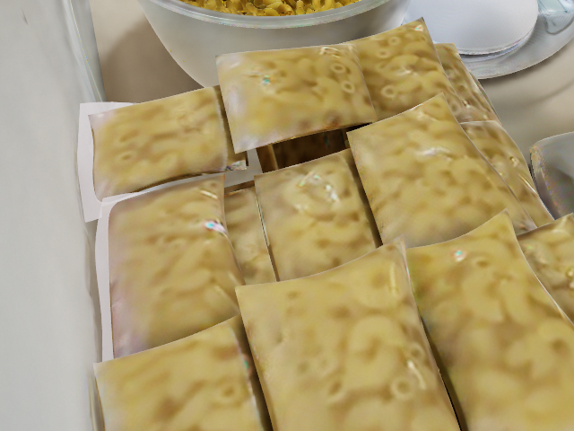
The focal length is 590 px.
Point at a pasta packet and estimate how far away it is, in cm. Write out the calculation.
Pixel: (317, 86)
Edge pixels: (224, 104), (362, 72)
Apparent span = sqrt((362 - 224)**2 + (104 - 72)**2) = 142 px
Real span ~ 6.3 cm
Depth = focal length * real span / apparent span = 590 * 6.3 / 142 = 26.2 cm
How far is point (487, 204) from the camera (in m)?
0.219
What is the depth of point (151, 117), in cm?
25.1
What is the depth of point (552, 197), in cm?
35.3
